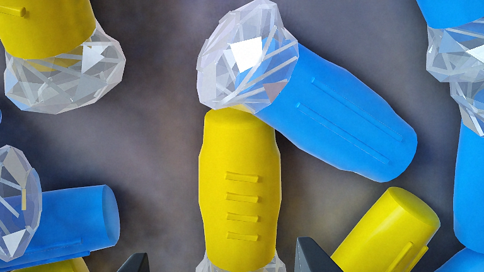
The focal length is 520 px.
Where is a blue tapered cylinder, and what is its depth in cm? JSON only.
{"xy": [238, 70], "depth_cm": 10.0}
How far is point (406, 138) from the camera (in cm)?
12.3
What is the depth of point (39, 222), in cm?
12.4
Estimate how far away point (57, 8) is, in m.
0.095
